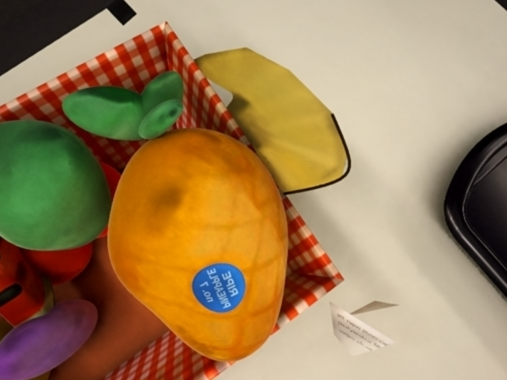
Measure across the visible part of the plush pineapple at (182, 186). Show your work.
True size ~ 13.1 cm
Edges: (149, 82), (237, 360)
Apparent size = sqrt((237 - 149)**2 + (360 - 82)**2) = 292 px
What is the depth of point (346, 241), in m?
0.270
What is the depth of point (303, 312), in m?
0.255
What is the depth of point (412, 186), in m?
0.284
